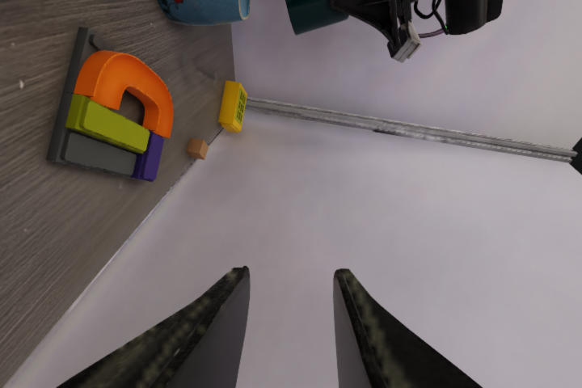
[request] How far must you still advance to be level with the small brown wooden block at pixel (196, 149)? Roughly is fine.
[reply] 38 centimetres
[request] Along the approach axis, how far is the orange curved toy at pixel (94, 80) ahead of the jaws? Roughly is fine.
[reply] 15 centimetres
[request] Along the line the hand is pointing, how far ahead of the fingertips does the purple rectangular block at pixel (144, 163) lie? Roughly is fine.
[reply] 23 centimetres
[request] From the wrist camera view, how far is the green rectangular block at pixel (107, 121) from the fingertips? Roughly is fine.
[reply] 28 centimetres
